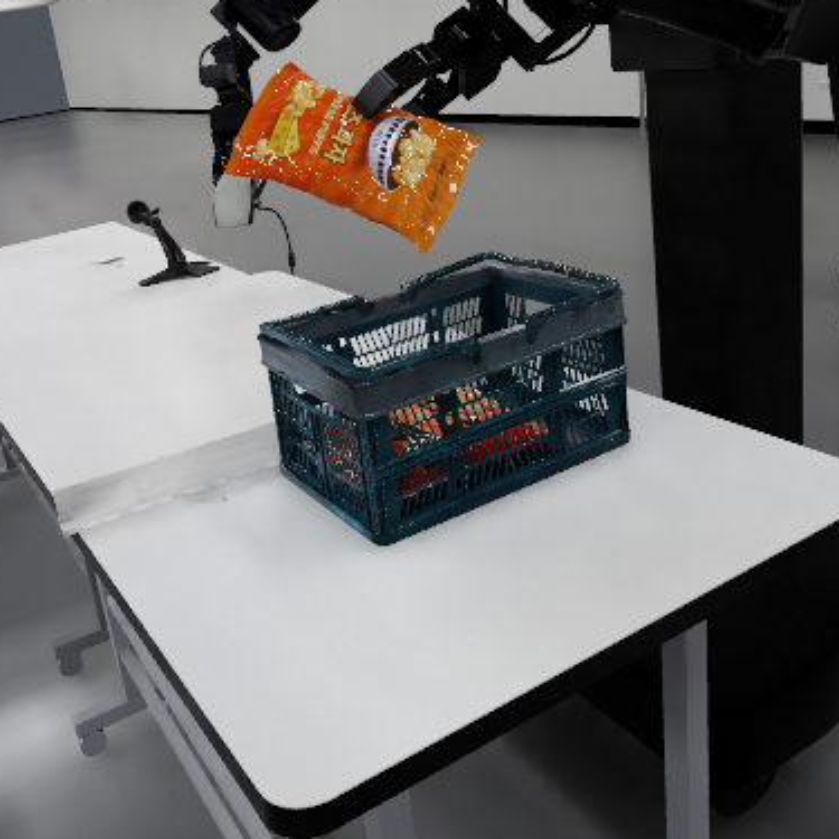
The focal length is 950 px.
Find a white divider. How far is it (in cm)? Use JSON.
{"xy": [124, 484], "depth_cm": 95.2}
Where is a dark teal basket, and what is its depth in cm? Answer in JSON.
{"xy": [571, 446], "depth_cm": 94.5}
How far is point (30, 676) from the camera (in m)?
1.98
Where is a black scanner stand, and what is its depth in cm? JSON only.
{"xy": [175, 269], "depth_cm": 206.0}
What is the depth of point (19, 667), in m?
2.01
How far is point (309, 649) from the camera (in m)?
0.71
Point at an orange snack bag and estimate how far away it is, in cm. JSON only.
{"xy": [417, 189], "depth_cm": 91.1}
